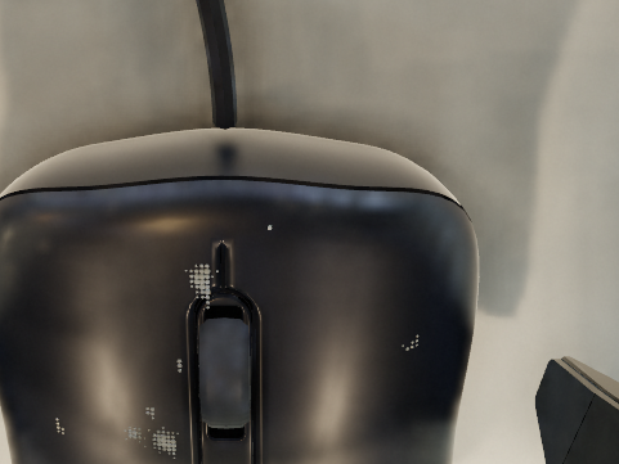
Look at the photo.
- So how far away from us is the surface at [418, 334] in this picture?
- 12.7 cm
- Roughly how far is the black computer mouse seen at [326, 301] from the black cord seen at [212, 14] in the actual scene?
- 3.5 cm
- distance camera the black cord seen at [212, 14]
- 11.1 cm
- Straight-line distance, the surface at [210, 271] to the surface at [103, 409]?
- 2.4 cm
